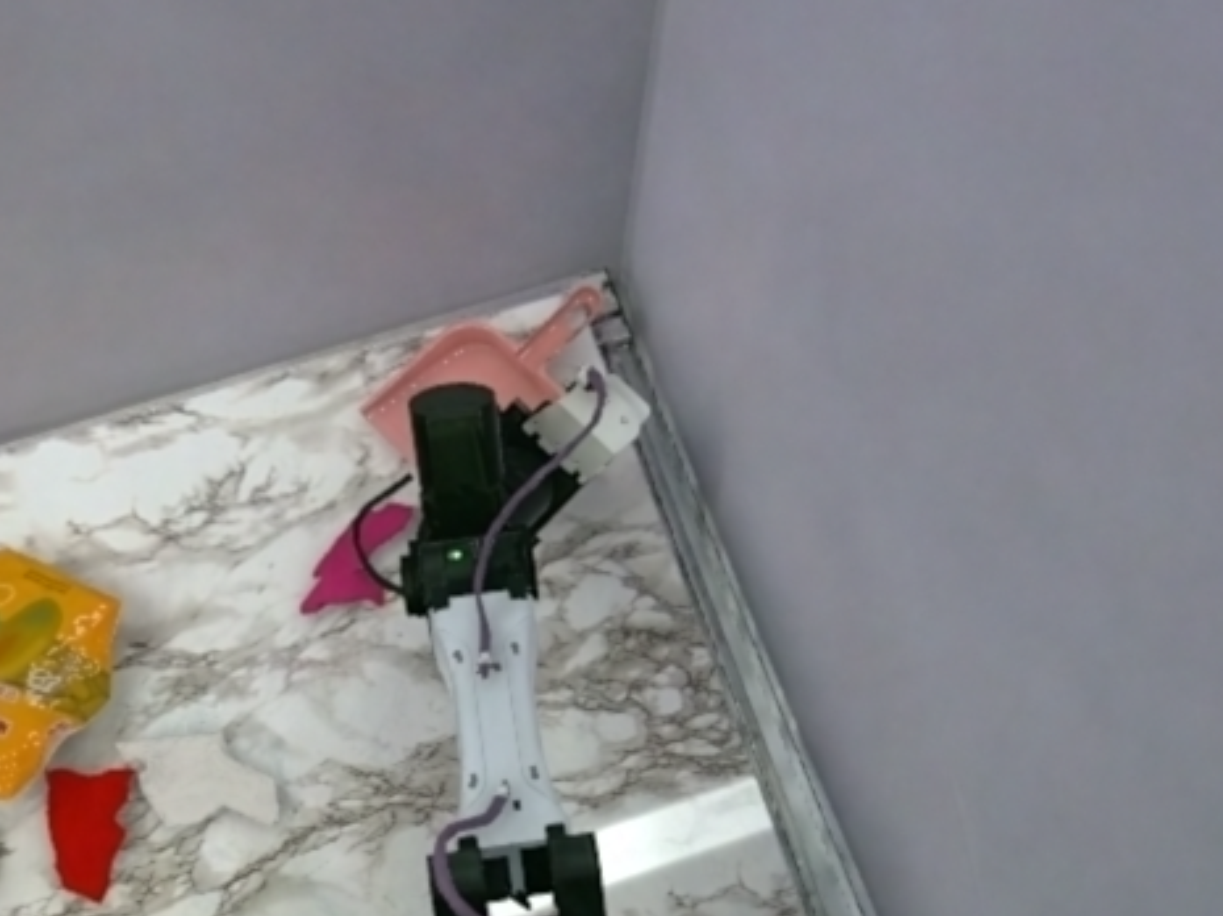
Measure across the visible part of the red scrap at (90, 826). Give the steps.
Actual size ≈ 9.2 cm
Edges: (90, 774), (90, 900)
Apparent size = 900 - 774 = 126 px
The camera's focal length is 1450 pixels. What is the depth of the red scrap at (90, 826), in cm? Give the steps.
Distance = focal length * actual size / apparent size = 1450 * 9.2 / 126 = 105.9 cm
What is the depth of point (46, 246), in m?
0.994
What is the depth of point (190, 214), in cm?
101.1
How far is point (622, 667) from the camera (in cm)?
113.1
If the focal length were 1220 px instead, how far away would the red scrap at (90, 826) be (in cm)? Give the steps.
Distance = focal length * actual size / apparent size = 1220 * 9.2 / 126 = 89.1 cm
